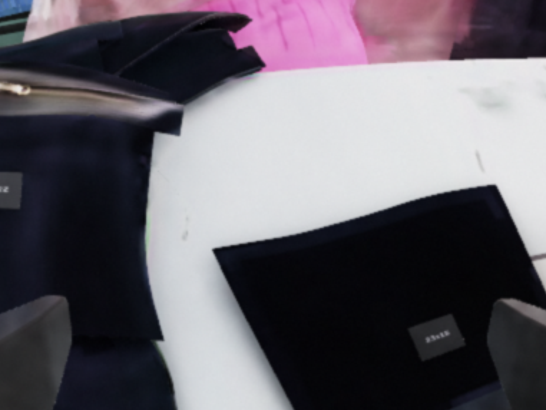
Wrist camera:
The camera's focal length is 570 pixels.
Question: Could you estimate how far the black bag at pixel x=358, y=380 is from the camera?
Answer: 351mm

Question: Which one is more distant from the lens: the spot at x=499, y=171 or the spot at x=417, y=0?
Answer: the spot at x=417, y=0

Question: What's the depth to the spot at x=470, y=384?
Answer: 353mm

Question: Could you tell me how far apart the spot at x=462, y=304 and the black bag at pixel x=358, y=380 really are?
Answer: 95mm

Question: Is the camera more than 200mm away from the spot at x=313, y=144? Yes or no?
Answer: yes

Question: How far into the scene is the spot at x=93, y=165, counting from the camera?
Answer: 363mm

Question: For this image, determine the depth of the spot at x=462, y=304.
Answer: 383mm

